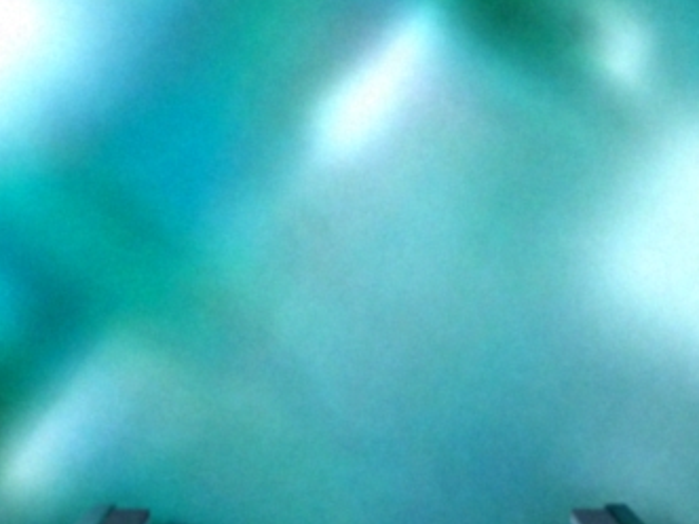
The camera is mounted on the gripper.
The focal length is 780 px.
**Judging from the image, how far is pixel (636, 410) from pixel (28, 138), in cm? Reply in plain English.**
Pixel (28, 138) lies at a distance from pixel (636, 410) of about 14.9cm.

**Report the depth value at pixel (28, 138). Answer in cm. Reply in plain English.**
The distance between the lens and pixel (28, 138) is 17.3cm.

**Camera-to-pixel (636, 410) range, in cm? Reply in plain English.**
The distance from the camera to pixel (636, 410) is 17.6cm.

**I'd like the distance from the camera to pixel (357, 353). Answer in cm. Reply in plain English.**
The camera sees pixel (357, 353) at a depth of 17.6cm.

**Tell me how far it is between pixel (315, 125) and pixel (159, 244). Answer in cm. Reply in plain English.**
The actual distance between pixel (315, 125) and pixel (159, 244) is close to 4.4cm.

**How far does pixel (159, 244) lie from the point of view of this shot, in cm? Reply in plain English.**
In camera coordinates, pixel (159, 244) has a depth of 17.5cm.

